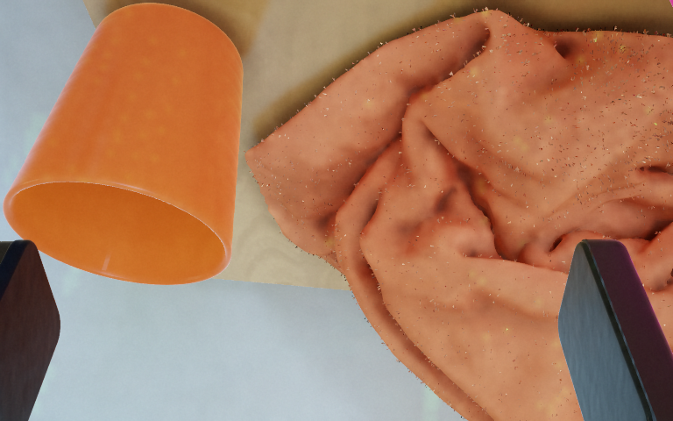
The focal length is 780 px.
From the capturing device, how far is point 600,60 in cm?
25.6

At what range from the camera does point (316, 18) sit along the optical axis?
0.931 feet

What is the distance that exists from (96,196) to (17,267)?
18.9cm

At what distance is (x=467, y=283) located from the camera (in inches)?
11.51

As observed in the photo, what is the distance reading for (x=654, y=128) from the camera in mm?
258

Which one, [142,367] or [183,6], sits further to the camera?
[142,367]

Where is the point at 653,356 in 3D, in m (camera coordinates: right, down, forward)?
(0.041, 0.019, 0.102)

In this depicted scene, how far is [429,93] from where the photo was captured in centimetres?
28.4

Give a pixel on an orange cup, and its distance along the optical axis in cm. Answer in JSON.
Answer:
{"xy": [113, 153], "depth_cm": 23.7}

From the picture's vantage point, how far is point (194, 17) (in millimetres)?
279

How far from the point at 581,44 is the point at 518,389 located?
131mm

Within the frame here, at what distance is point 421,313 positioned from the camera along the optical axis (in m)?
0.315

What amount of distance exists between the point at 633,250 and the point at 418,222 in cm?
8.4

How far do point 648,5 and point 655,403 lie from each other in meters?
0.199

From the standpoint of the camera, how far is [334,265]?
16.84 inches

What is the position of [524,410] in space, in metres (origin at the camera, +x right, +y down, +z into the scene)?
(0.072, 0.077, 0.299)

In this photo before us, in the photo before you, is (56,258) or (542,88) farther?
(56,258)

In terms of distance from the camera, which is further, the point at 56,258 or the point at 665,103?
the point at 56,258
